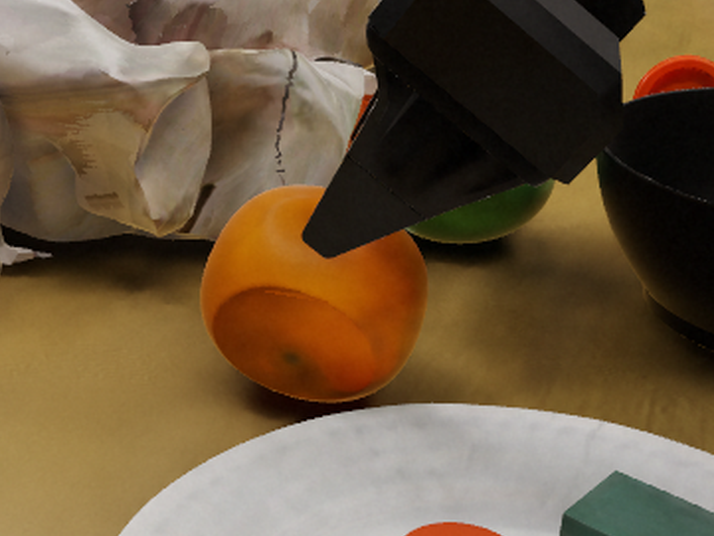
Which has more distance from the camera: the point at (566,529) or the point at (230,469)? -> The point at (230,469)
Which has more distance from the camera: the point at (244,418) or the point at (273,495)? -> The point at (244,418)
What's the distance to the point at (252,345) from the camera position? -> 42 centimetres
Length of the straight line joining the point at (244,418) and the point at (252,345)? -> 3 centimetres
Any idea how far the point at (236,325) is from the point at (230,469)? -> 6 centimetres
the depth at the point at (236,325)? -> 41 centimetres
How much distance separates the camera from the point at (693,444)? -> 43 centimetres
